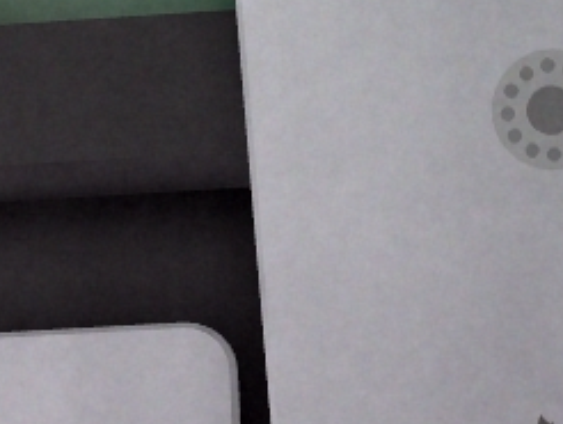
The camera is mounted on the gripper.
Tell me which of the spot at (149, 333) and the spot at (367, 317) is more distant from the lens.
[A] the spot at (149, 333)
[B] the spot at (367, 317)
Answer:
A
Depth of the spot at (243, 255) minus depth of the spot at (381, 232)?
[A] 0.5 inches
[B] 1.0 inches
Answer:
B
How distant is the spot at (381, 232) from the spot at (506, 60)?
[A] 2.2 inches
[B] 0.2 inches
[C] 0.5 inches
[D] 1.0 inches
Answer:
D
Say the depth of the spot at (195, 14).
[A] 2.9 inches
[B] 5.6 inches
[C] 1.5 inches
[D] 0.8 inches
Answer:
B
